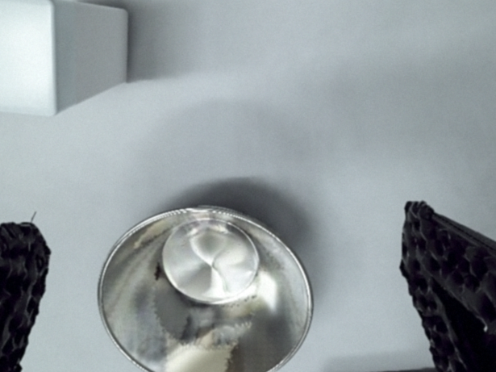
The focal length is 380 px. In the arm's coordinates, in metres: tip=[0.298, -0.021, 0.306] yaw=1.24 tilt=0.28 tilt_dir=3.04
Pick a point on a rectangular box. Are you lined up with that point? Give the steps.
Rectangular box: pixel (19, 77)
Where the gripper would land: (234, 91)
Gap right in the picture ≈ -0.106 m
Gap up in the picture ≈ 0.031 m
Picture right, in the arm's axes = (cos(yaw), sin(yaw)) = (cos(1.24), sin(1.24)) = (0.325, 0.946)
Picture up, in the arm's axes = (-sin(yaw), cos(yaw)) = (-0.946, 0.325)
Move = gap right × picture right + gap up × picture up = -0.106 × (0.325, 0.946) + 0.031 × (-0.946, 0.325) = (-0.064, -0.090) m
Goal = tip + move = (0.298, -0.021) + (-0.064, -0.090) = (0.234, -0.111) m
Distance to move = √((-0.064)² + (-0.090)²) = 0.110 m
Lined up (within 0.02 m)? 0.110 ≥ 0.02, so no
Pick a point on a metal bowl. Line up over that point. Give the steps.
Metal bowl: pixel (179, 289)
Where the gripper would land: (234, 91)
Gap right in the picture ≈ -0.060 m
Gap up in the picture ≈ -0.190 m
Picture right, in the arm's axes = (cos(yaw), sin(yaw)) = (cos(1.24), sin(1.24)) = (0.325, 0.946)
Picture up, in the arm's axes = (-sin(yaw), cos(yaw)) = (-0.946, 0.325)
Move = gap right × picture right + gap up × picture up = -0.060 × (0.325, 0.946) + (-0.190) × (-0.946, 0.325) = (0.160, -0.119) m
Goal = tip + move = (0.298, -0.021) + (0.160, -0.119) = (0.458, -0.140) m
Distance to move = √(0.160² + (-0.119)²) = 0.199 m
Already lined up (within 0.02 m)? 0.199 ≥ 0.02, so no
